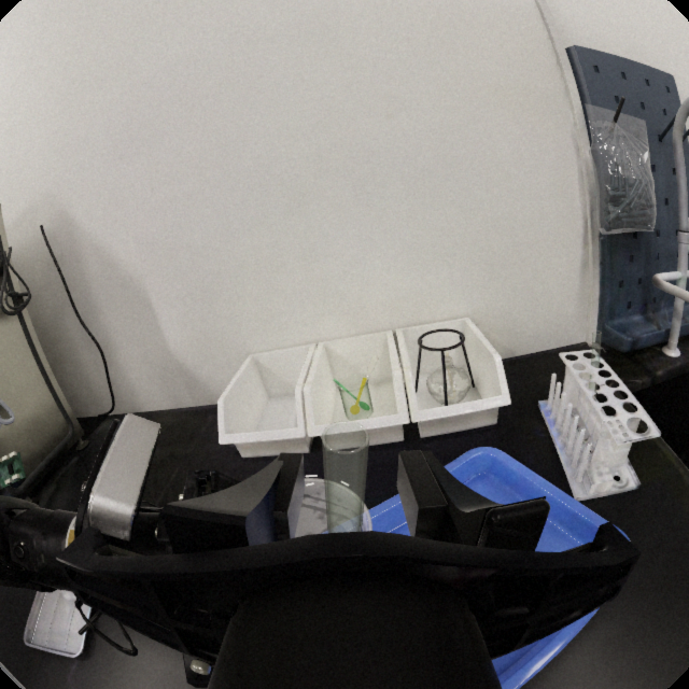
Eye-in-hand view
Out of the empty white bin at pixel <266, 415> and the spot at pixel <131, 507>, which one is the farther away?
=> The empty white bin at pixel <266, 415> is further.
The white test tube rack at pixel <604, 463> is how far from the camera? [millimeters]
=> About 318 millimeters from the camera.
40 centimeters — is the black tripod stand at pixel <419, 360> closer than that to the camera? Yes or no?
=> No
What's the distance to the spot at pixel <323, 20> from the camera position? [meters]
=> It's roughly 0.411 meters from the lens.
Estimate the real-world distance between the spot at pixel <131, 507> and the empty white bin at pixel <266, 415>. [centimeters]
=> About 58.5 centimeters, straight-line.
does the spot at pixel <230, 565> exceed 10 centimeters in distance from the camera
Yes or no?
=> No
